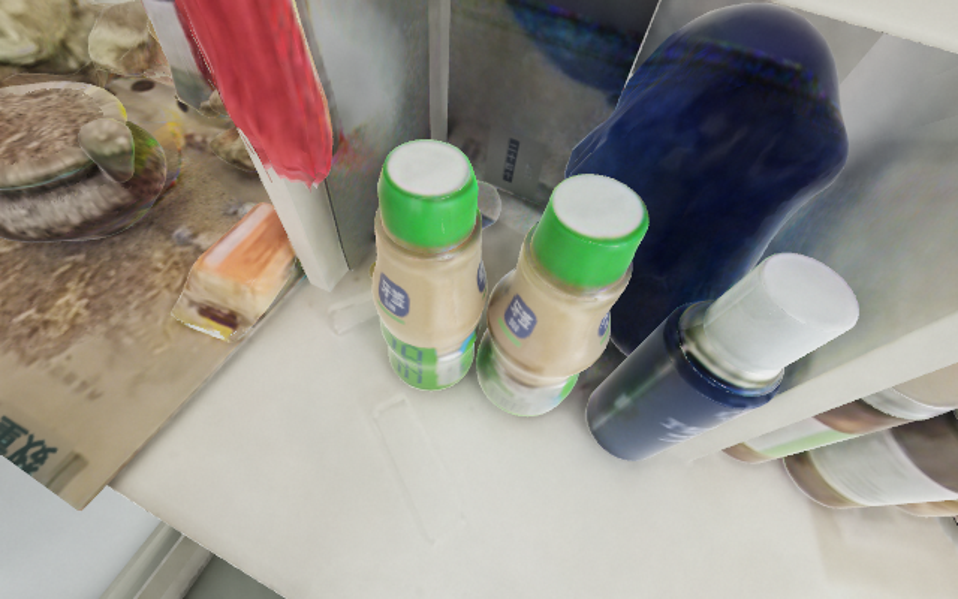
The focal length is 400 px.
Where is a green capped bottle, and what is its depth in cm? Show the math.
Location: (557, 340)
Opposite edges: (489, 301), (603, 352)
Span in the image = √((603 − 489)² + (352 − 301)²) = 125 px
Physical span ≈ 6.2 cm
Depth = focal length × physical span ÷ span in the image = 400 × 6.2 ÷ 125 = 19.8 cm
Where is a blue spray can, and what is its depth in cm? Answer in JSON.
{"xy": [657, 412], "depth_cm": 19.6}
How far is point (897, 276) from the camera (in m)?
0.140
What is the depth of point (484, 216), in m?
0.334
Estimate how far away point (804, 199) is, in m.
0.193
